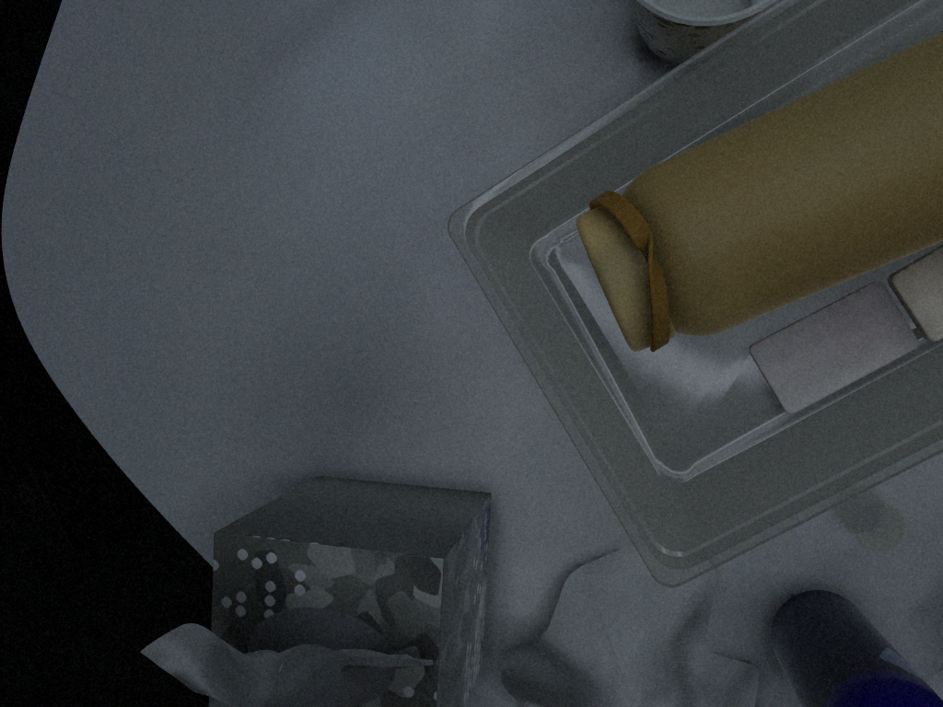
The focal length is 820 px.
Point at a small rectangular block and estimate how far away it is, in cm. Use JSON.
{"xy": [850, 334], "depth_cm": 43.9}
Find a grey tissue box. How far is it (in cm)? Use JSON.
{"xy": [383, 591], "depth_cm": 36.8}
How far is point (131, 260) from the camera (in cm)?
52.4
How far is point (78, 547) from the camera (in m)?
1.284
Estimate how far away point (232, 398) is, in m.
0.516
